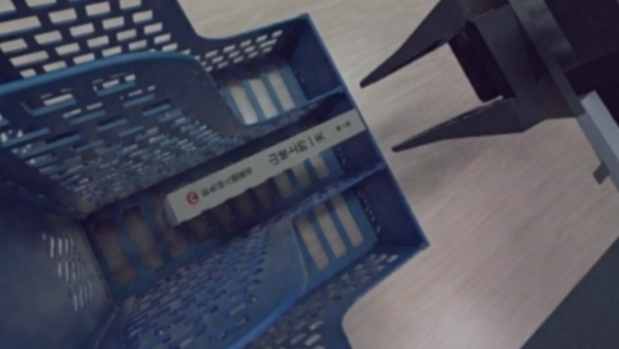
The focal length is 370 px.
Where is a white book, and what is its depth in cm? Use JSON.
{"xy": [340, 125], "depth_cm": 23.1}
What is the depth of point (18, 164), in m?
0.138
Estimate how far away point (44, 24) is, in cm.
19.9
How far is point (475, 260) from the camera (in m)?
0.463
